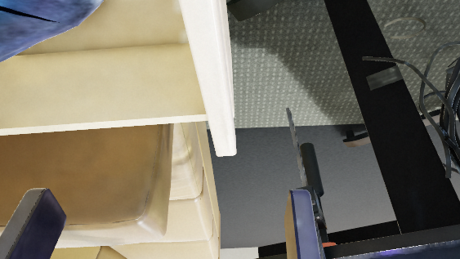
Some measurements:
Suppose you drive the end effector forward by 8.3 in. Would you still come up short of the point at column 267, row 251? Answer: No
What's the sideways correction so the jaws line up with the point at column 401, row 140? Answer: Roughly 10.5 in right for the point at column 401, row 140.
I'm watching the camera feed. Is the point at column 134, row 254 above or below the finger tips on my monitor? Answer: The point at column 134, row 254 appears below the finger tips in the image.
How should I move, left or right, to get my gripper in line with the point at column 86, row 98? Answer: Left, judging by the image.
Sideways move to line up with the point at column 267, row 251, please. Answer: From here, 2.8 in right.
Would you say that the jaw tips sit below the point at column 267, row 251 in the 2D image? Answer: No.
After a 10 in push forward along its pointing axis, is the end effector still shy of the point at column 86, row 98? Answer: No
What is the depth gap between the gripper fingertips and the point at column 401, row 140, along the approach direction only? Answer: 9.5 in along the approach axis.
